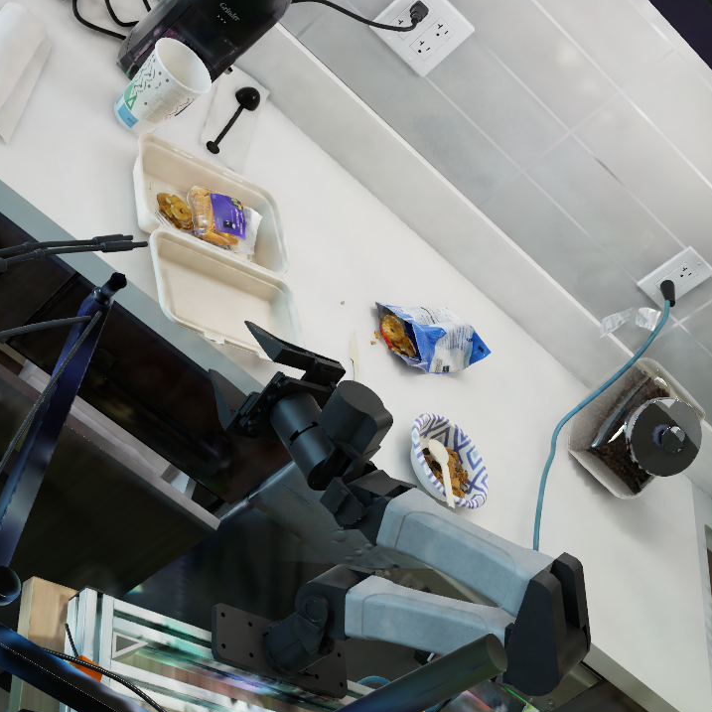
- Which is nearer in depth, the white napkin @ column 222, row 97 or pixel column 230, row 342?
- pixel column 230, row 342
- Which of pixel column 167, row 344 and pixel column 465, row 211 is the camera farther from?
- pixel column 465, row 211
- Could you estimate how far the jar lid @ column 669, row 452 is from the camera? Roughly is fine.
- 2.0 m
- Pixel column 385, row 131 is less than 4 m from camera, true? Answer yes or no.
- yes
- Tell me the distance between the white napkin @ column 222, row 97 and the jar lid @ column 669, row 452. Roughly is fine.
- 0.9 m
- Estimate depth: pixel column 339, row 64. Roughly is fine.
- 2.0 m
- Can you estimate how far pixel column 526, row 376 is from pixel column 704, row 246? Roughly is fine.
- 0.4 m
- Need depth of pixel column 704, row 246 from the camera. Roughly is fine.
- 2.1 m
